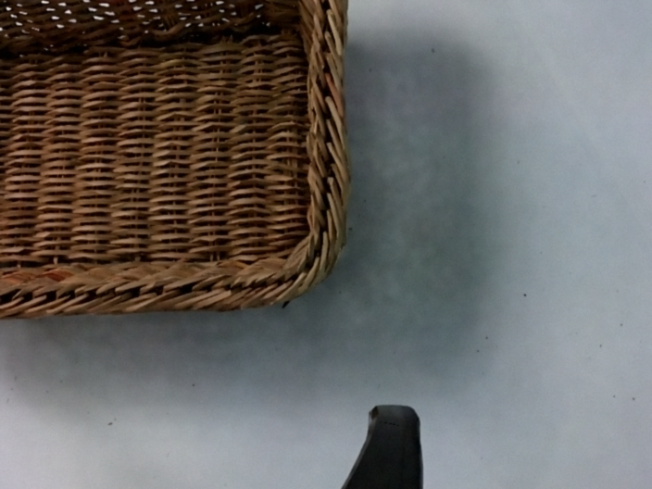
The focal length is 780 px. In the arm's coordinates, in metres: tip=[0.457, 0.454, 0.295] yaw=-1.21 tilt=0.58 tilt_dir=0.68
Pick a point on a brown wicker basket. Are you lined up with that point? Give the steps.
Brown wicker basket: pixel (325, 49)
Where the gripper would land: (563, 420)
Gap right in the picture ≈ -0.110 m
Gap up in the picture ≈ 0.181 m
Picture right, in the arm's axes = (cos(yaw), sin(yaw)) = (cos(-1.21), sin(-1.21)) = (0.353, -0.936)
Picture up, in the arm's axes = (-sin(yaw), cos(yaw)) = (0.936, 0.353)
Move = gap right × picture right + gap up × picture up = -0.110 × (0.353, -0.936) + 0.181 × (0.936, 0.353) = (0.131, 0.167) m
Target = tip + move = (0.457, 0.454) + (0.131, 0.167) = (0.588, 0.621) m
Distance to move = √(0.131² + 0.167²) = 0.212 m
Lined up (within 0.02 m)? 0.212 ≥ 0.02, so no
